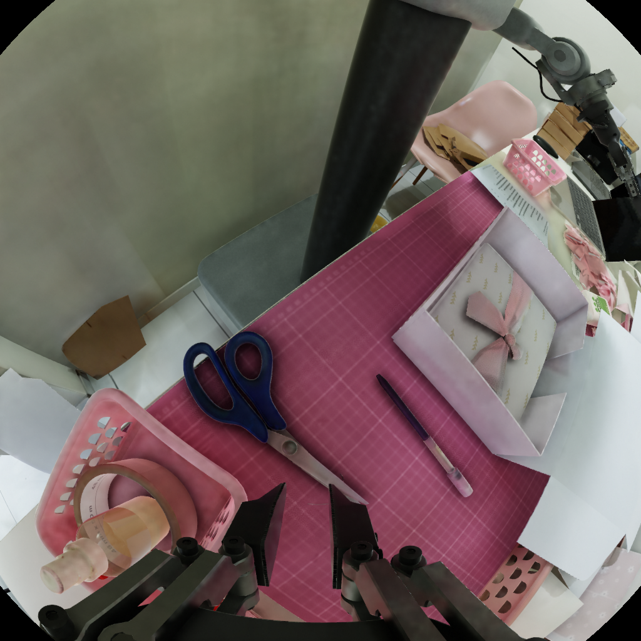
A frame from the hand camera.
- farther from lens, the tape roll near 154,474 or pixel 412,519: pixel 412,519
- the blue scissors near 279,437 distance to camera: 20.8 centimetres
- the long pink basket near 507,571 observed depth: 17.1 centimetres
